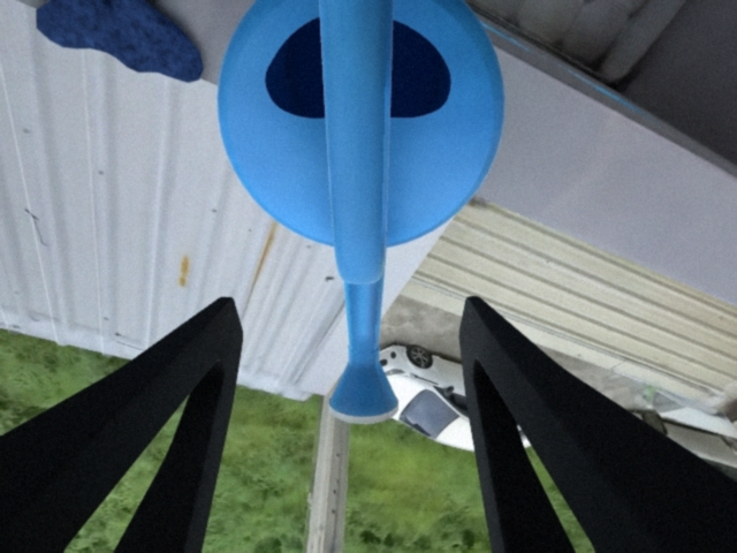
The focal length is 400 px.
The dark blue cloth at pixel (69, 24) is how far from the camera?
approx. 0.260 m
The spot at pixel (53, 6) is how far from the camera?
approx. 0.253 m
The blue watering can at pixel (320, 154) is how far from the camera?
approx. 0.179 m
The spot at pixel (123, 84) is how far from the camera?
approx. 1.183 m
The spot at pixel (591, 206) is how far from the camera?
approx. 0.353 m
